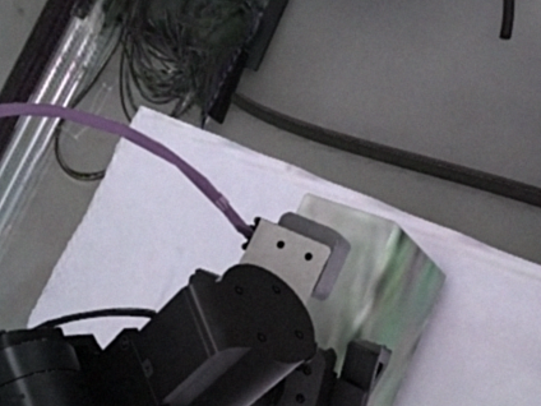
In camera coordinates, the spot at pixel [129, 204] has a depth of 85.5 centimetres.
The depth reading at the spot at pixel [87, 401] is 40.2 centimetres.
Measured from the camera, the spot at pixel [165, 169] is 85.0 centimetres away.
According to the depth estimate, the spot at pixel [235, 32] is 152.3 centimetres from the camera.
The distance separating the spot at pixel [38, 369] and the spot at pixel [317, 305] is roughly 22.8 centimetres.
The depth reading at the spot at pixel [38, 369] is 39.4 centimetres.
